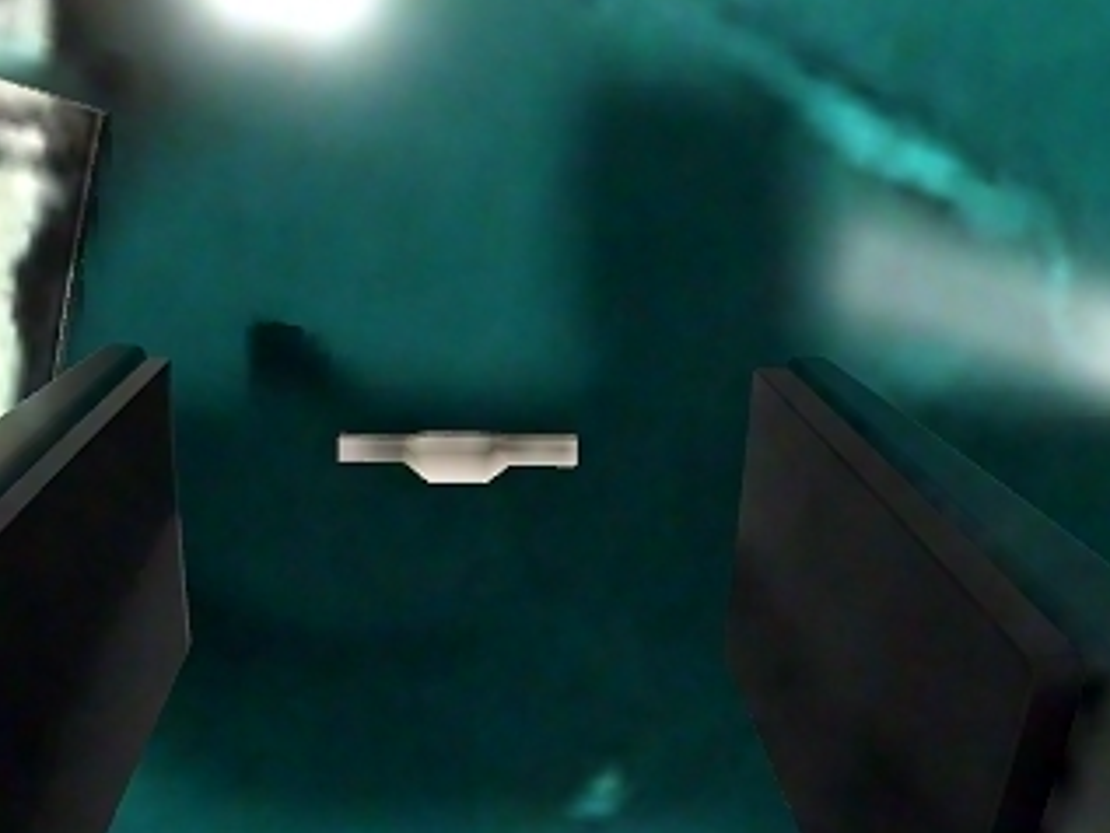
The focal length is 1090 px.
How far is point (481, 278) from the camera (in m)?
0.127
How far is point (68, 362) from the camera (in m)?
0.130
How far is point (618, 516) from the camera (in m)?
0.134
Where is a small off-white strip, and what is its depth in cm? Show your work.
Pixel: (418, 449)
Endpoints: (339, 456), (576, 456)
Apparent size = 576 - 339 = 237 px
True size: about 2.9 cm
Depth = focal length * true size / apparent size = 1090 * 2.9 / 237 = 13.3 cm
